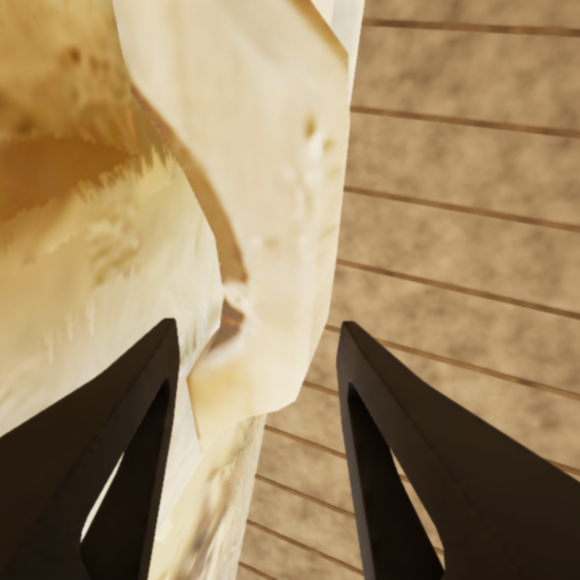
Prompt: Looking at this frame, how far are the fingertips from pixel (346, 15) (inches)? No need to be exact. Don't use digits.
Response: Eight inches

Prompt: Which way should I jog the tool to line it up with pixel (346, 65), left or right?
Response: Right

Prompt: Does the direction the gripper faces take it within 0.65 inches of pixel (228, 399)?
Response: No

